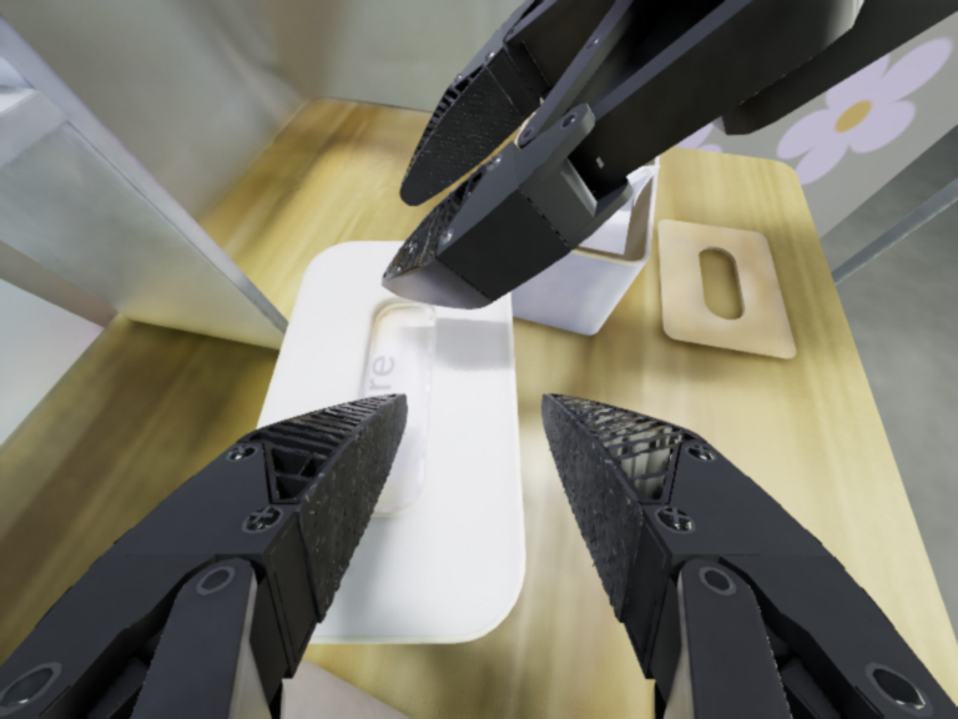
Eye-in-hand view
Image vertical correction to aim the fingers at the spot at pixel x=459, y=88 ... up
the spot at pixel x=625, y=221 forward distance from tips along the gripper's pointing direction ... 0.111 meters
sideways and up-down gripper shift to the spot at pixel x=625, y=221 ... 0.094 meters to the right and 0.074 meters up
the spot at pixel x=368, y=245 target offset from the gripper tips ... 0.060 meters to the left, 0.059 meters up and 0.081 meters forward
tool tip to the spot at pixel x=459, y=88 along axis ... 0.063 meters
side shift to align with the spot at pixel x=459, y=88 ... 0.007 meters to the left
